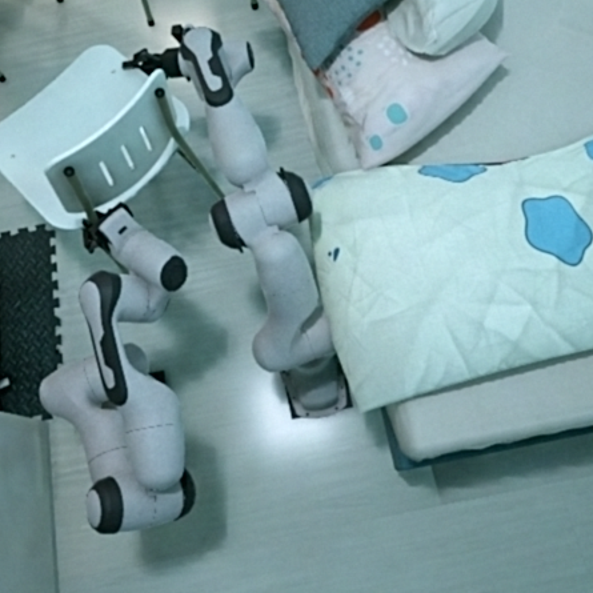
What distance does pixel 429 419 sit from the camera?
1.306 metres

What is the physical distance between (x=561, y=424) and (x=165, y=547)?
3.367 feet

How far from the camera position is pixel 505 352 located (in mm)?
1234

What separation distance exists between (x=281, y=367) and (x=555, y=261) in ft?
1.979

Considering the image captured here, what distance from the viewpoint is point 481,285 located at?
1.225 metres

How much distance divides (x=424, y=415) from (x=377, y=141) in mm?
583

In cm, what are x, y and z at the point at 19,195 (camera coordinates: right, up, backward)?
(-90.0, 32.8, -198.9)

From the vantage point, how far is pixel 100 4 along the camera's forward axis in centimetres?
218.5

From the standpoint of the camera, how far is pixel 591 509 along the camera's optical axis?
1652mm

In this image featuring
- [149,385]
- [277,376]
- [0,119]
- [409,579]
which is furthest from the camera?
[0,119]

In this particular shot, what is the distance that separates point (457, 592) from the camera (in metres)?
1.616

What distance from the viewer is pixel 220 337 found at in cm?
182.3

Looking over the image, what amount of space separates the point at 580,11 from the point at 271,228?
951 millimetres

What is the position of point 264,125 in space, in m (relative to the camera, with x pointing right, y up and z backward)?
(-0.104, 0.552, -2.008)

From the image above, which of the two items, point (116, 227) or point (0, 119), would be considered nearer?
point (116, 227)

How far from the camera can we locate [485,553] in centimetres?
163.7

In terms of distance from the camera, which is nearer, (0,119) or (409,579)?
(409,579)

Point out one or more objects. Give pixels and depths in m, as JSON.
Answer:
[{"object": "blue patterned pillow", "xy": [457, 267], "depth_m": 1.237}, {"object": "grey pillow", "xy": [319, 12], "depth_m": 1.328}, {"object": "white chair", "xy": [96, 164], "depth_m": 1.206}]
